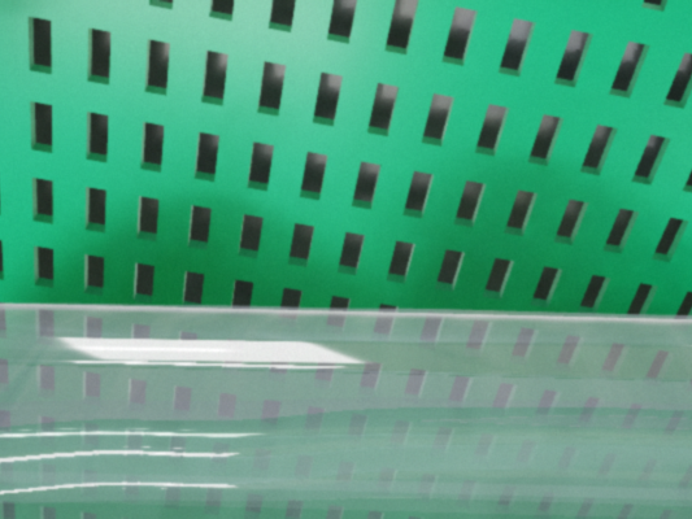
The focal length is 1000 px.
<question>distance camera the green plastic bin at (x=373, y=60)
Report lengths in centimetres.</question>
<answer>12.1 centimetres.</answer>
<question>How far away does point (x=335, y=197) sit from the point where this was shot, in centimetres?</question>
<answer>Its depth is about 13.3 centimetres.</answer>
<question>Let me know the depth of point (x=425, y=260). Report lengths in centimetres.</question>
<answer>The camera is 13.9 centimetres from point (x=425, y=260).</answer>
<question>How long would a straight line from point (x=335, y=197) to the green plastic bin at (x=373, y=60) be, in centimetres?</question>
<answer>Around 2.1 centimetres, point to point.</answer>
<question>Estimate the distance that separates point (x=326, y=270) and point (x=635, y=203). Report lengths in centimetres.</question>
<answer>4.3 centimetres or so.</answer>
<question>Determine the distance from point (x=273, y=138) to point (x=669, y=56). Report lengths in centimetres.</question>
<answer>Around 5.0 centimetres, point to point.</answer>
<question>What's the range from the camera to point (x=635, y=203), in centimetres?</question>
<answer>About 13.2 centimetres.</answer>
